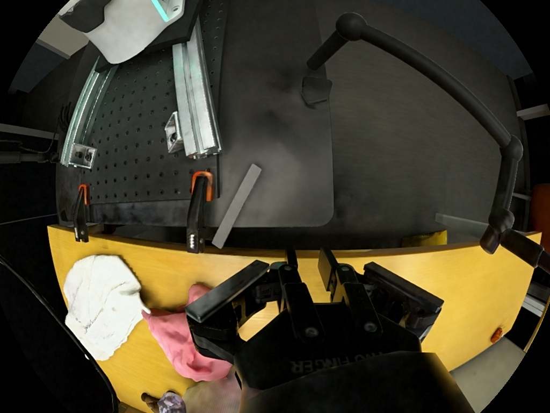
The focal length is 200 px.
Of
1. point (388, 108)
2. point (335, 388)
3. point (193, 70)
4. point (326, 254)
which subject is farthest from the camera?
point (388, 108)

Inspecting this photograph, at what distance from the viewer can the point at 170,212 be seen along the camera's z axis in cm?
27.3

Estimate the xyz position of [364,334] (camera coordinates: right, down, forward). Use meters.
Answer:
(0.035, 0.051, 0.063)

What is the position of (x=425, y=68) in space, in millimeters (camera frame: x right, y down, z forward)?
(144, -132, 120)

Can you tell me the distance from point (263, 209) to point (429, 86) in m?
1.507

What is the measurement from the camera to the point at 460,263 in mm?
275

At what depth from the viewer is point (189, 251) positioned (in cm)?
23.1

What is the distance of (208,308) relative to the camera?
0.248 ft

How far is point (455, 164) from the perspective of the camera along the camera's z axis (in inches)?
37.77

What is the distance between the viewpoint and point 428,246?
30.5 centimetres

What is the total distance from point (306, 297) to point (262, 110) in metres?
0.249

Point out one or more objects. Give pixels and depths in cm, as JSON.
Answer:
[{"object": "flat grey bar", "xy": [224, 224], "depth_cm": 26.4}, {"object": "white towel", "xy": [105, 320], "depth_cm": 29.5}]

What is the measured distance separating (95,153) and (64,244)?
26.9cm

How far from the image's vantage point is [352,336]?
68 mm

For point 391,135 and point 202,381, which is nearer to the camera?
point 202,381

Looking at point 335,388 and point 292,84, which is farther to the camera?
point 292,84

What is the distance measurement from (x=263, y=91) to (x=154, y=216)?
0.251 meters

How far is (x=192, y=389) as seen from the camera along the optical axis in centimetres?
29.8
